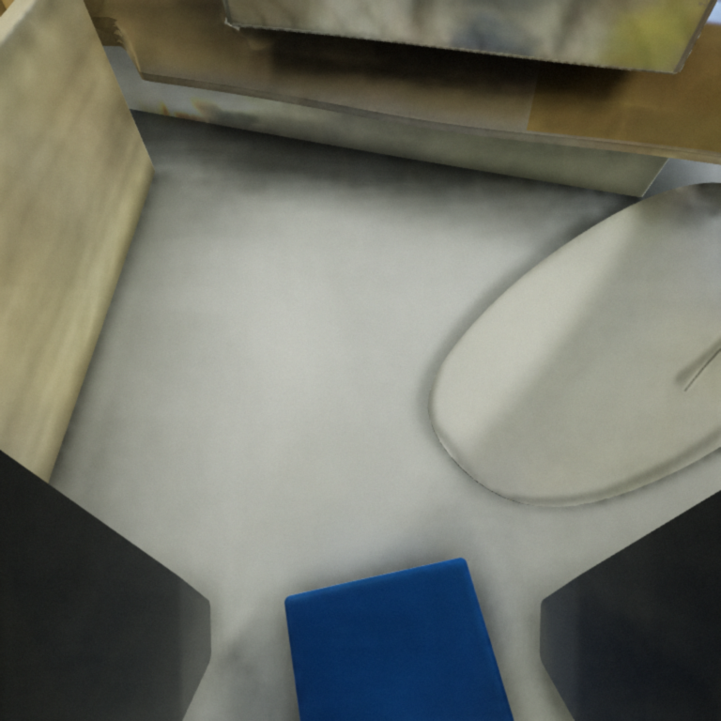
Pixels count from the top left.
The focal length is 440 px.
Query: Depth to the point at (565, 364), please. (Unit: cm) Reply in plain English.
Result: Depth: 12 cm.
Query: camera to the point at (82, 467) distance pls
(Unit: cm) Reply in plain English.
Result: I'd estimate 11 cm.
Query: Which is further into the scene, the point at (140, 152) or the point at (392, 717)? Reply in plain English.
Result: The point at (140, 152) is farther.
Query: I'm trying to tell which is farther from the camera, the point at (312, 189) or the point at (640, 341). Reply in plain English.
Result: The point at (312, 189) is further away.
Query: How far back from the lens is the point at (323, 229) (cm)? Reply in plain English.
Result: The camera is 15 cm from the point at (323, 229).
